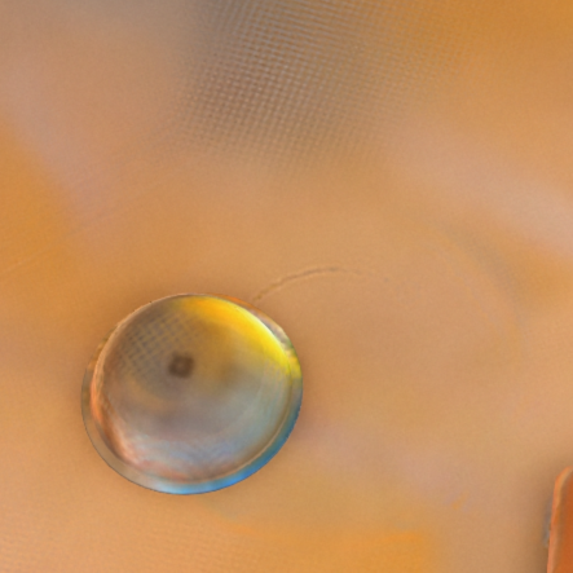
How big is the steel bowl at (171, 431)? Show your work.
True size: about 5.7 cm
Edge pixels: (81, 393), (302, 393)
Apparent size = 302 - 81 = 221 px
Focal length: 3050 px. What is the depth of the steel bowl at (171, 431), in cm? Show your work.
Depth = focal length * true size / apparent size = 3050 * 5.7 / 221 = 78.7 cm
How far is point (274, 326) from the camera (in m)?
0.790
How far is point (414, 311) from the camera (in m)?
0.788
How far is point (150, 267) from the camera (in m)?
0.804
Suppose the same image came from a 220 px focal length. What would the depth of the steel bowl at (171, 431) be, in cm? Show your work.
Depth = focal length * true size / apparent size = 220 * 5.7 / 221 = 5.7 cm
